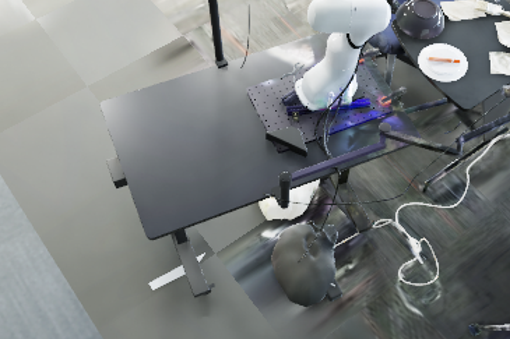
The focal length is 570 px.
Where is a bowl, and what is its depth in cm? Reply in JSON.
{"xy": [426, 20], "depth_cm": 225.9}
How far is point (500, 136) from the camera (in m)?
2.838
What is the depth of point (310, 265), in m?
2.513
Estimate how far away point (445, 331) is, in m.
2.486
